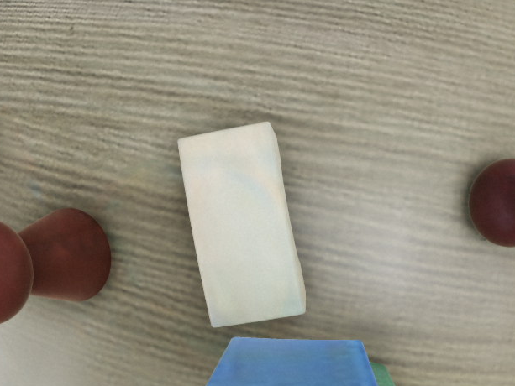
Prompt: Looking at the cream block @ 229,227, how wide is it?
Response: 30 mm

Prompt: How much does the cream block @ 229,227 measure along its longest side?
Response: 60 mm

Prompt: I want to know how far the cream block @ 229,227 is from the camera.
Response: 131 mm

